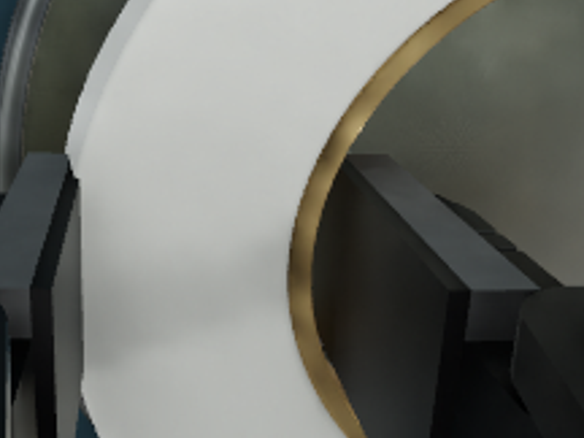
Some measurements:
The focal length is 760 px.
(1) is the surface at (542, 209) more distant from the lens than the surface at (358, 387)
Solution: yes
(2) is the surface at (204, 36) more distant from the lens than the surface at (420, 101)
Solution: no
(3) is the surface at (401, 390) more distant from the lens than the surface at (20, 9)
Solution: no
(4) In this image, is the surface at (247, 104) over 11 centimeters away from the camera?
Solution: no
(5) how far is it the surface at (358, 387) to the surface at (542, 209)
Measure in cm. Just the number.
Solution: 6.4
